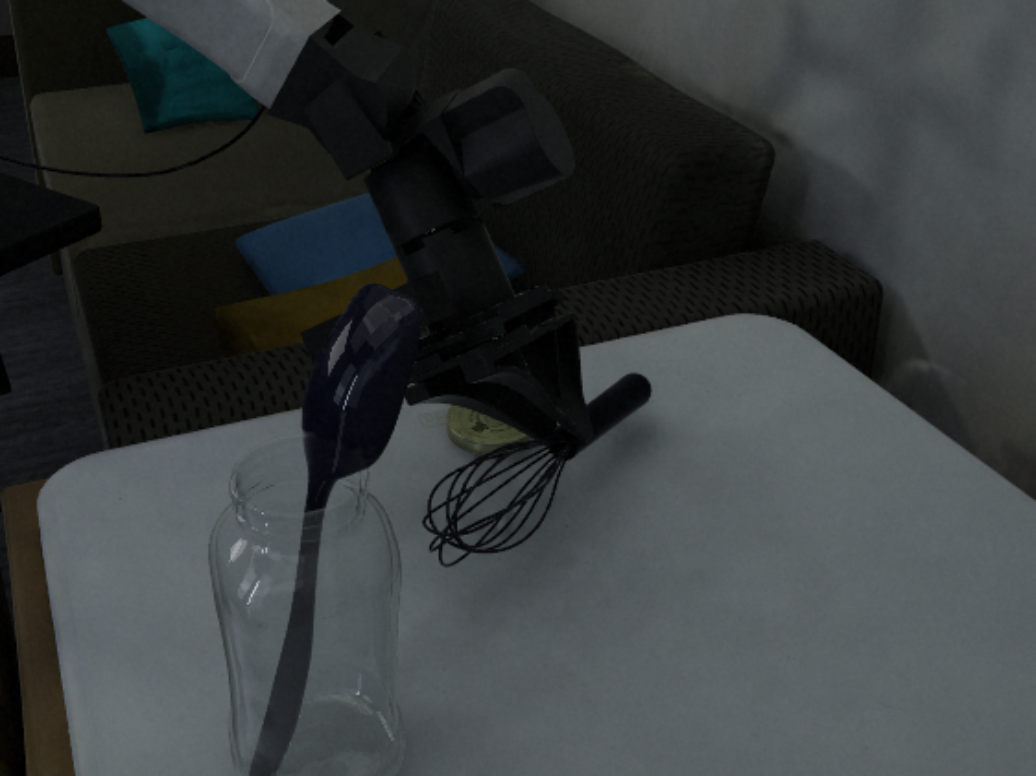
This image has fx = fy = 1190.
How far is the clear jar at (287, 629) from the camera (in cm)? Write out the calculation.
Physical size ≈ 7.7 cm
Edge pixels: (221, 637), (397, 617)
Apparent size = √((397 − 221)² + (637 − 617)²) = 177 px
Distance = focal length × physical size ÷ apparent size = 1190 × 7.7 ÷ 177 = 51.8 cm
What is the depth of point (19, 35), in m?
2.214
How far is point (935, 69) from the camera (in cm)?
106.2
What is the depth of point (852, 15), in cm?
115.2
